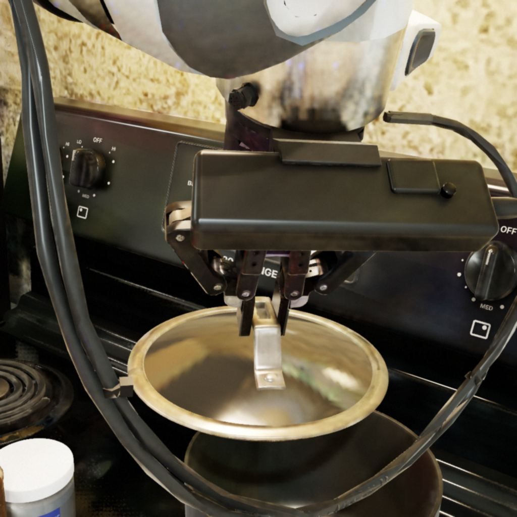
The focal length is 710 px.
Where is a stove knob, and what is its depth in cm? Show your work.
Position in the image: (82, 174)
Edges: (85, 188), (90, 149)
Size in pixels = sqrt((90 - 85)^2 + (188 - 149)^2) = 39 px
Real size ≈ 4.6 cm
Depth = focal length * real size / size in pixels = 710 * 4.6 / 39 = 83.7 cm
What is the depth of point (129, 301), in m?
0.86
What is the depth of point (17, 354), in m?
0.87
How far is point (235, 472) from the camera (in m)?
0.57
